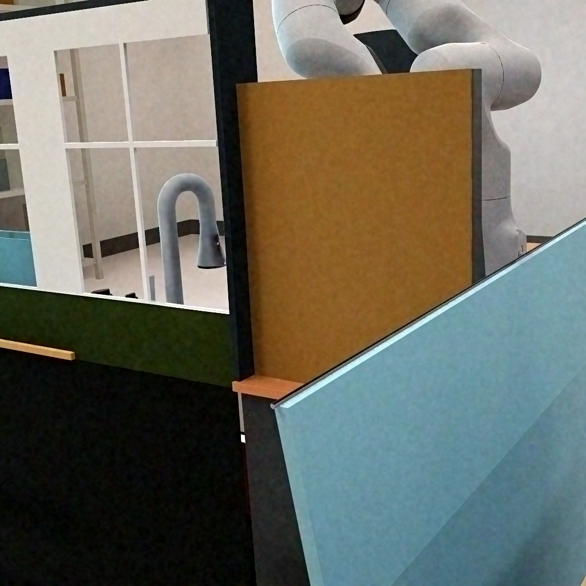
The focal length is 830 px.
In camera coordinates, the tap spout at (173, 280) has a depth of 49.7 inches.
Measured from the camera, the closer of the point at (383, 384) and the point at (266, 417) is the point at (383, 384).
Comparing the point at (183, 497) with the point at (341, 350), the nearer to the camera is the point at (341, 350).
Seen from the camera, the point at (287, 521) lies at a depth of 46.1 inches.
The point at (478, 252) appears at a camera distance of 39.1 inches.
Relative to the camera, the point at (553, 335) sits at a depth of 41.1 inches.
